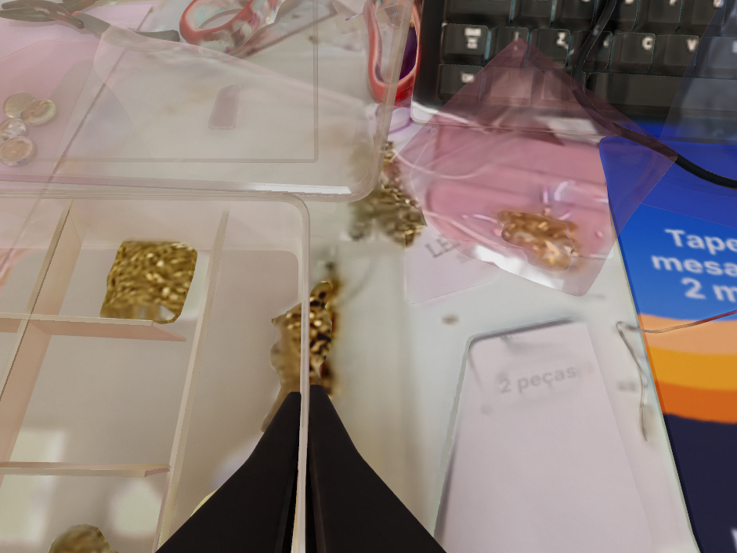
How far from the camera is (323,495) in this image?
62 millimetres

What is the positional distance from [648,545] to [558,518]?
2.8cm

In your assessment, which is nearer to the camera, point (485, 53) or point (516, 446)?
point (516, 446)

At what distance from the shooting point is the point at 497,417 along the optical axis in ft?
0.53

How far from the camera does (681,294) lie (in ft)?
0.62

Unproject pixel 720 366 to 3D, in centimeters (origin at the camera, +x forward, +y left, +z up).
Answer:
(17.9, -12.9, -3.2)

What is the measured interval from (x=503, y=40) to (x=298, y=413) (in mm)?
197

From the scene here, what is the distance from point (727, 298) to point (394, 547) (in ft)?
0.65

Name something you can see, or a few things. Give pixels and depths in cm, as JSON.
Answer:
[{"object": "paper card", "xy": [509, 502], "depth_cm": 15.0}, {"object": "gold beads", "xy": [153, 285], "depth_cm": 13.7}]

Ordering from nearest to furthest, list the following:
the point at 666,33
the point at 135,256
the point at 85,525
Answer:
1. the point at 85,525
2. the point at 135,256
3. the point at 666,33

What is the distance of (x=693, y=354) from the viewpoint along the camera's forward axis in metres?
0.18

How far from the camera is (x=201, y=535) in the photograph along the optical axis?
0.06m

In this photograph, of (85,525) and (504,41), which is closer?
(85,525)

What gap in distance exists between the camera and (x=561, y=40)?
207 millimetres

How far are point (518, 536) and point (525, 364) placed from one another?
5.5 centimetres

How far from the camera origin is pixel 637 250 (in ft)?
0.65

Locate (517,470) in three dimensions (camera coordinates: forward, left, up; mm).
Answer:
(155, -48, -64)

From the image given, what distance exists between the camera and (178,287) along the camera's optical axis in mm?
140
